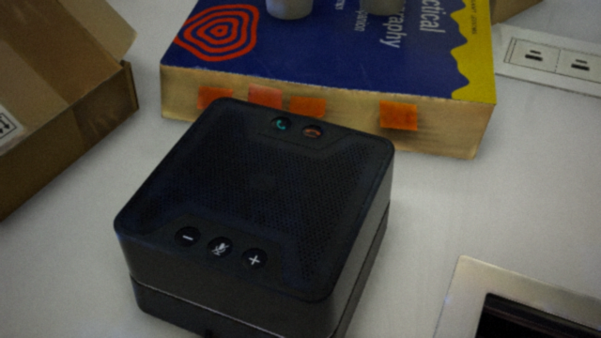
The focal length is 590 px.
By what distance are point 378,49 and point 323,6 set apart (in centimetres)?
7.5

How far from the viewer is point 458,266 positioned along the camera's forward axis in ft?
1.164

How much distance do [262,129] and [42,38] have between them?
0.180 metres

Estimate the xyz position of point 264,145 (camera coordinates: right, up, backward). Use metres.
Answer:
(-0.020, 0.014, -0.331)

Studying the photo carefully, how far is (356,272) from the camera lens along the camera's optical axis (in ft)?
0.997

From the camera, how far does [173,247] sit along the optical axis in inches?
11.06

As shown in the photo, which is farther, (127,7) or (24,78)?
(127,7)

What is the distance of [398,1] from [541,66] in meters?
0.138

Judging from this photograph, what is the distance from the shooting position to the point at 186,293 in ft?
0.977

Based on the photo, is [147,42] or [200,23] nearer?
[200,23]

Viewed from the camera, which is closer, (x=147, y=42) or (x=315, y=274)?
(x=315, y=274)

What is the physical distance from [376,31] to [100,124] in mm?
222

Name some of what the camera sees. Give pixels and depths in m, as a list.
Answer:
- black box [236,268]: 0.272 m

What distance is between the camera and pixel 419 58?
0.433 meters

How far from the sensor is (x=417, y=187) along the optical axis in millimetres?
404

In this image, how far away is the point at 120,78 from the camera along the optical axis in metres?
0.431

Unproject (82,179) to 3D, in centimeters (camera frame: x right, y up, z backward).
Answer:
(-15.4, -0.8, -41.4)

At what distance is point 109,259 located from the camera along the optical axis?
14.34 inches
